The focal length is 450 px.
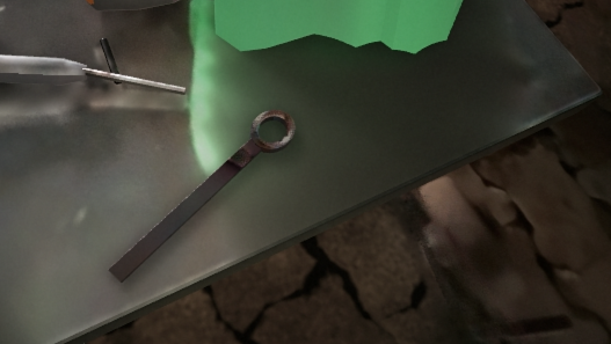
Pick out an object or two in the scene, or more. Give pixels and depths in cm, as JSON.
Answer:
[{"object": "grey handled screwdriver", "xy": [65, 68], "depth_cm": 31.0}]

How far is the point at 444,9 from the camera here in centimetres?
37.9

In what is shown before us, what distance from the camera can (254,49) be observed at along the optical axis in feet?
1.190

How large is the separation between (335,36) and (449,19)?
9.8 cm

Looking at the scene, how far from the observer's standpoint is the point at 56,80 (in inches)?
12.13

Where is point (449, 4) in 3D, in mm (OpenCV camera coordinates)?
(114, -134, 378)

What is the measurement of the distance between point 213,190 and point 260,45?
0.434 feet

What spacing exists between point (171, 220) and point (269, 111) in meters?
0.109

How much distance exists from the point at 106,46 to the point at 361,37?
0.200m

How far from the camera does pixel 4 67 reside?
30.1 centimetres

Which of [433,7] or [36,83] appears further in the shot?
[433,7]

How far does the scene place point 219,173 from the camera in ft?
1.013

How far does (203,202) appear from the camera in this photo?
0.978 feet

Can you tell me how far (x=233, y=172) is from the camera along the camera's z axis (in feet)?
1.021

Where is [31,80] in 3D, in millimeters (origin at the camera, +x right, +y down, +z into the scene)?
(-198, -67, 305)

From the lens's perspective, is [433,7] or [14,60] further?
[433,7]

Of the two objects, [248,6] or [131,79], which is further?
[248,6]

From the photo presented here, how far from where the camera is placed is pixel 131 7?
34.5 centimetres
